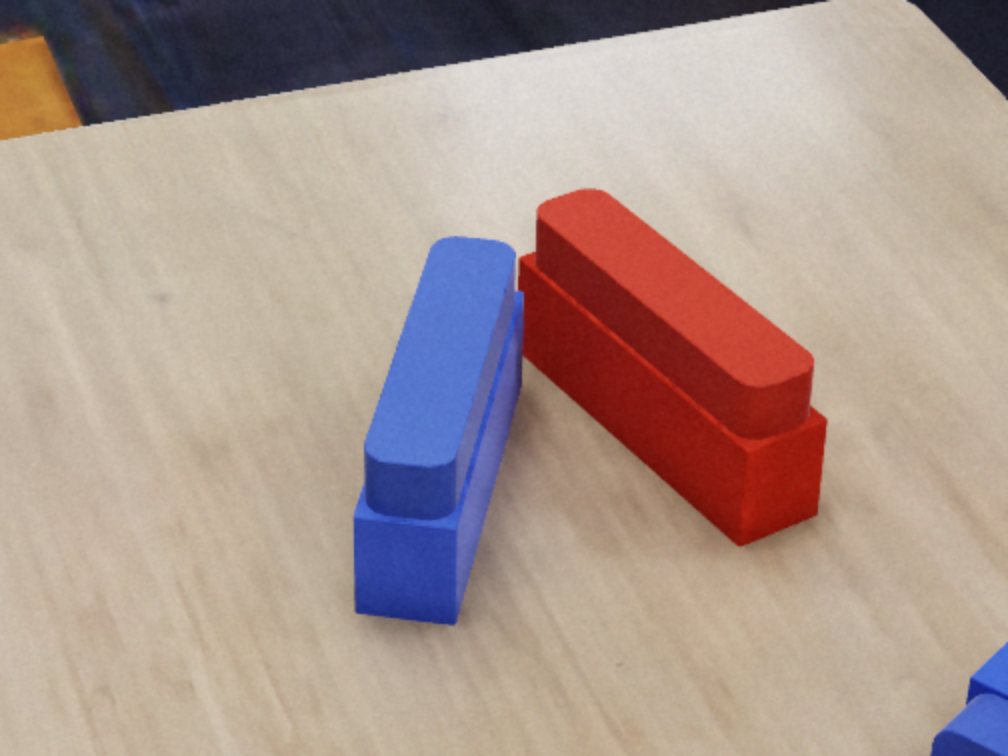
1. Longest side of the red block at pixel 673,375 — how long (m)?
0.128 meters
